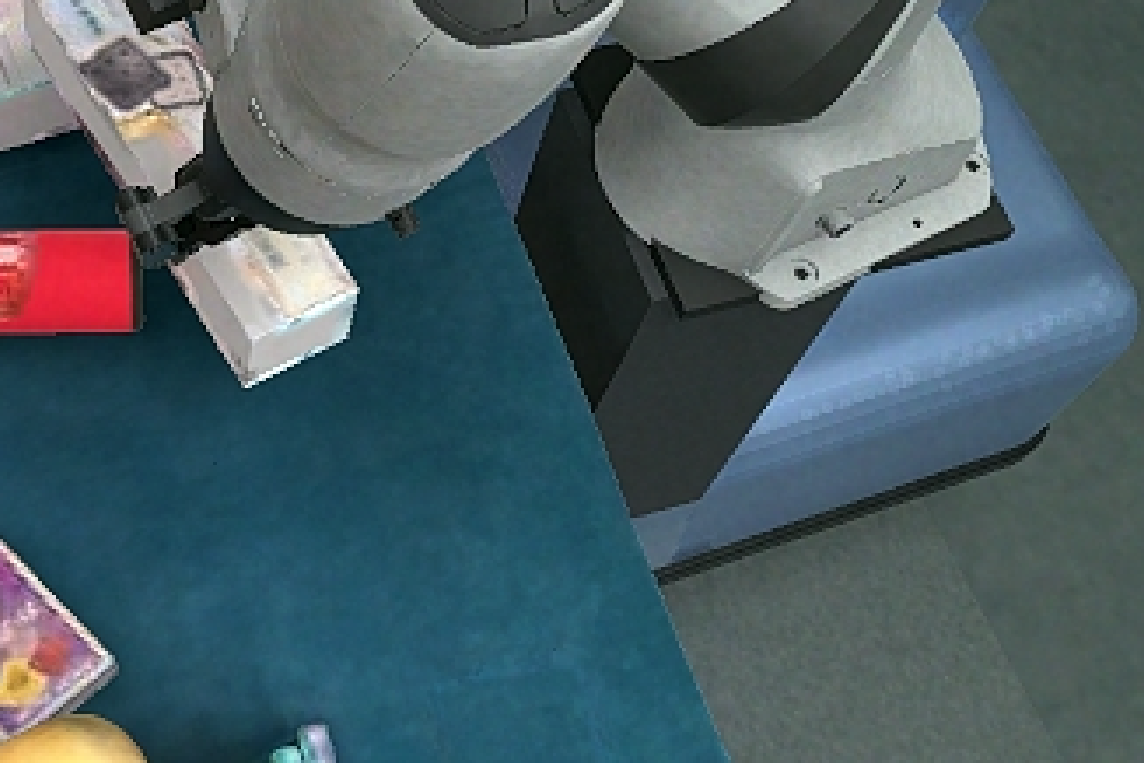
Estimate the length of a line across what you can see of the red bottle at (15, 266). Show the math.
True size ≈ 4.7 cm
Edge pixels: (15, 231), (15, 331)
Size in pixels = 331 − 231 = 100 px
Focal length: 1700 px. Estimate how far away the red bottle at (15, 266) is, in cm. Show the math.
Depth = focal length × true size / size in pixels = 1700 × 4.7 / 100 = 79.9 cm
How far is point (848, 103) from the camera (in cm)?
80.3
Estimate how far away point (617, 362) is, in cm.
96.5
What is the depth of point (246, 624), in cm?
79.7
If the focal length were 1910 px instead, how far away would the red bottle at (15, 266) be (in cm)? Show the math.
Depth = focal length × true size / size in pixels = 1910 × 4.7 / 100 = 89.8 cm
